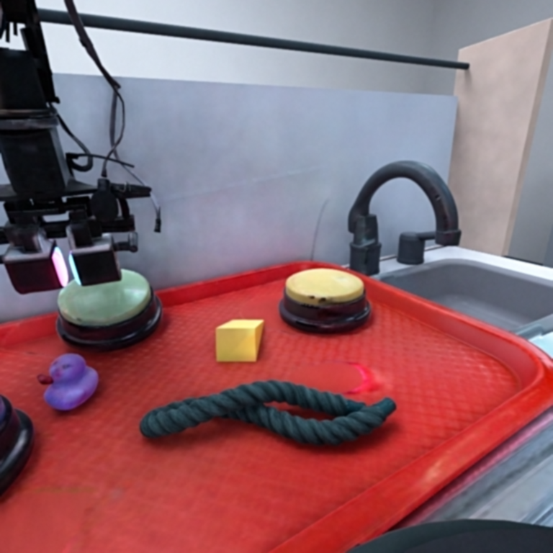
i need the depth for the tap handle at pixel 415,253
Give it in centimetres.
Answer: 45.5 cm
what is distance of the yellow wedge block at pixel 232,345 to the camera
Give it in centimetres.
Answer: 24.8 cm
In this picture, how far from the camera is the green button at pixel 83,325 in centimetres?
Answer: 25.9 cm
What depth does the camera see the purple rubber duck at pixel 67,367 at in centimetres?
Answer: 19.9 cm
Depth estimate for the dark green rope at pixel 229,406, please. Give it in centimetres.
Answer: 17.8 cm
Estimate how far from the lens the yellow button at pixel 319,307 is. Give it in centimetres.
Answer: 27.5 cm
Compare the surface at 231,430 with the surface at 276,39: which one is closer to the camera?
Answer: the surface at 231,430
Camera-to-surface at 255,37 range in centimetres?
Answer: 32.2 cm
